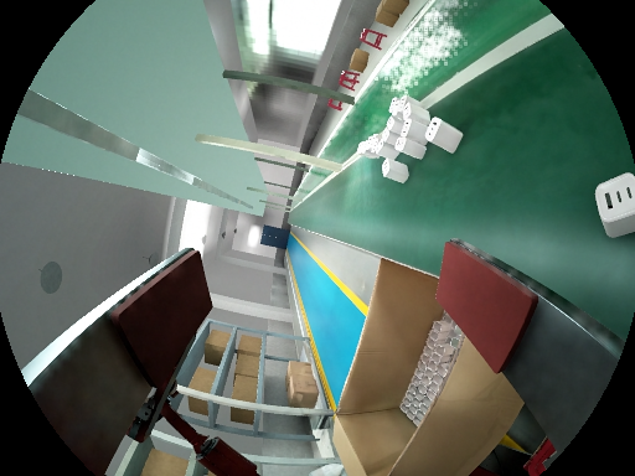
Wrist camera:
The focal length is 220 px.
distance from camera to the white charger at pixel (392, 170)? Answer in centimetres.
45.2 cm.
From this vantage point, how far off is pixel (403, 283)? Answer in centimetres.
61.1 cm.
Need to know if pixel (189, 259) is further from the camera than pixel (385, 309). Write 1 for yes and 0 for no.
0
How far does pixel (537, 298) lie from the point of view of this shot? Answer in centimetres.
3.0 cm.
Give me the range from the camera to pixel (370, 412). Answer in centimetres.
60.9 cm.
